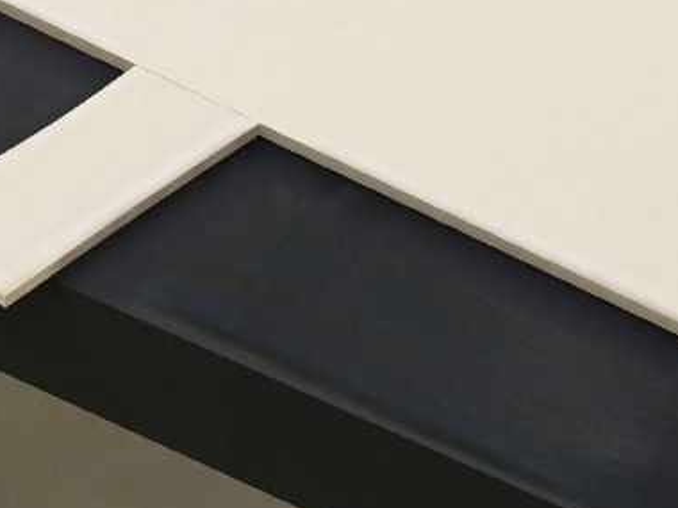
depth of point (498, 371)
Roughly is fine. 41 cm
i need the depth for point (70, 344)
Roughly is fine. 42 cm
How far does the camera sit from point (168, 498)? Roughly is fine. 146 cm
